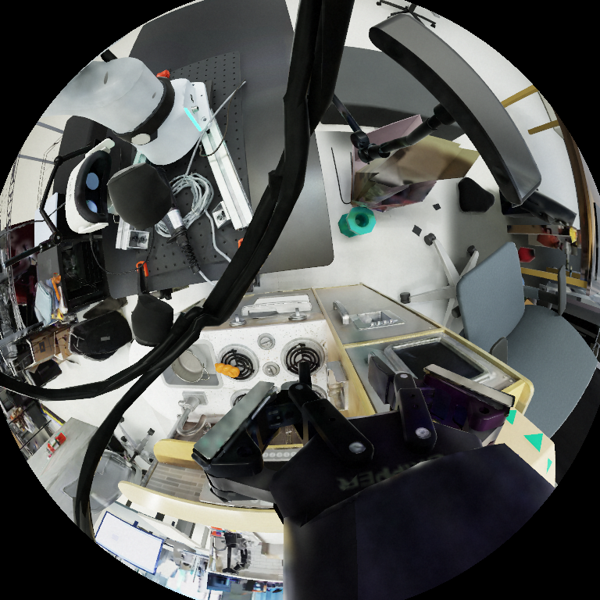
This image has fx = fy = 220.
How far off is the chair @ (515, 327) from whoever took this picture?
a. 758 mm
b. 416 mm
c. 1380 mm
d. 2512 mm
a.
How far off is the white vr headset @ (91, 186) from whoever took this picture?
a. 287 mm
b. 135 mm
a.
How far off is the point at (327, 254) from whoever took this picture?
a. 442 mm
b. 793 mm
a.
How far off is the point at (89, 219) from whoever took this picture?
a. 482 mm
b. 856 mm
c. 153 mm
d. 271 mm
d.
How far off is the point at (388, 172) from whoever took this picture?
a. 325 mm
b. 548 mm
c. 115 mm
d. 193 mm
b.
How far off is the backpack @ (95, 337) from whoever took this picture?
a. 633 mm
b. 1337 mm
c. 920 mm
c.
